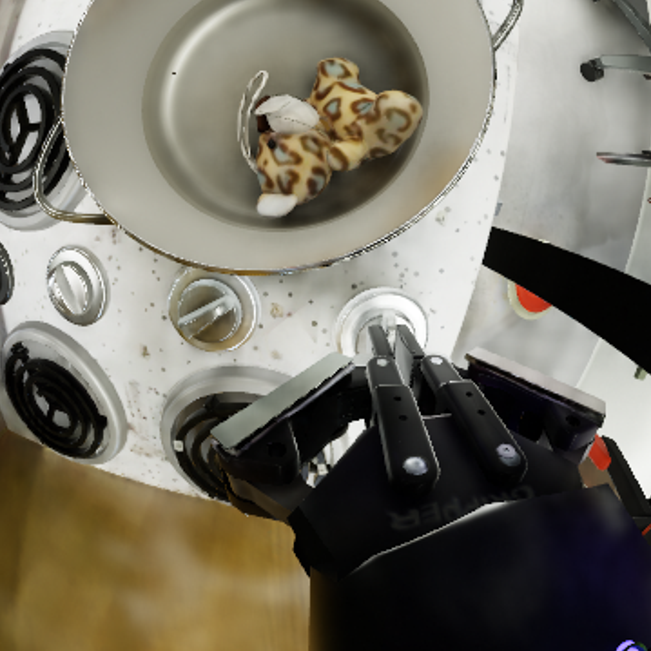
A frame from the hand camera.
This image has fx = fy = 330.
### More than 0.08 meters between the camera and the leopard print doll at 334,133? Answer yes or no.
yes

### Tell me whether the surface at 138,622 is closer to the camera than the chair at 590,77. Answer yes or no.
yes

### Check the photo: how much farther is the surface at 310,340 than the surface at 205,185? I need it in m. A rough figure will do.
0.05 meters

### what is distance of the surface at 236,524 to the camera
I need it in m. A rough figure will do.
0.23 meters

